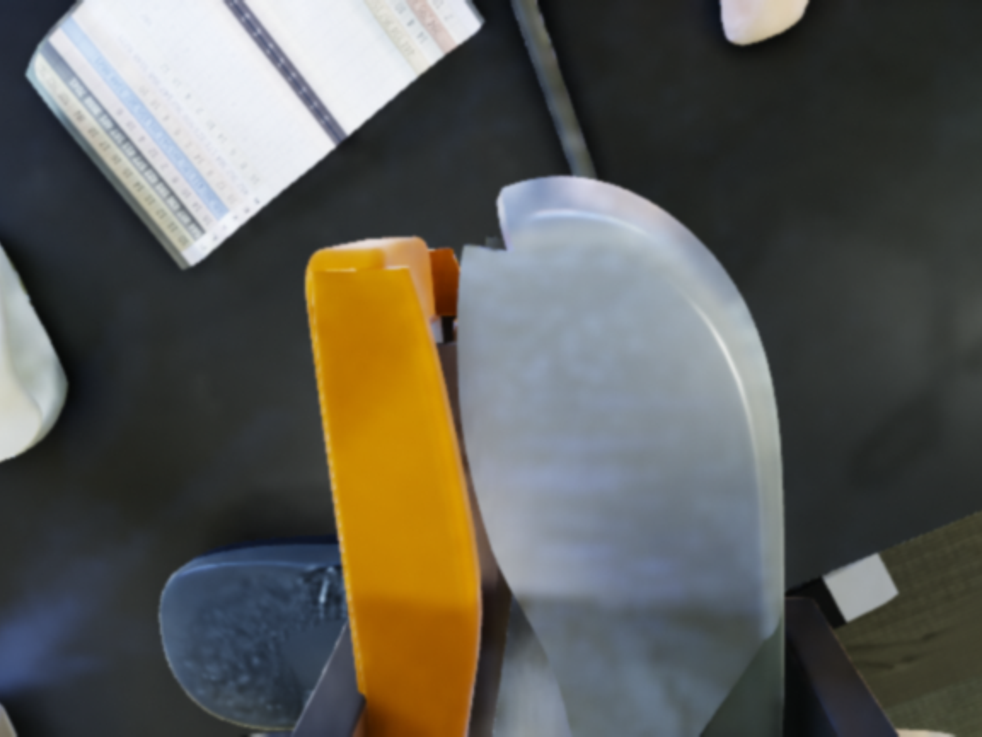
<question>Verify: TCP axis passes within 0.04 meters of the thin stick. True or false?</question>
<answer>false</answer>
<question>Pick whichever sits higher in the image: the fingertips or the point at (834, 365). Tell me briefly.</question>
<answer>In the image, the point at (834, 365) appears higher than the fingertips.</answer>
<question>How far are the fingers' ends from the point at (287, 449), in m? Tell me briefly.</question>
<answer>Close to 0.230 meters.</answer>
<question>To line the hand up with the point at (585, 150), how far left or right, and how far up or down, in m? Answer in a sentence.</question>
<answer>That's 0.007 meters to the right and 0.088 meters up.</answer>
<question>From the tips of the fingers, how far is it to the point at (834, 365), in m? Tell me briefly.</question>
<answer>approx 0.213 meters</answer>
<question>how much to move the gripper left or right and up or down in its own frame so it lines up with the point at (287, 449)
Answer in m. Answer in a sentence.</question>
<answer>In the gripper frame, pointing the fingers straight at the point at (287, 449) calls for a shift of 0.118 meters to the left and 0.033 meters down.</answer>
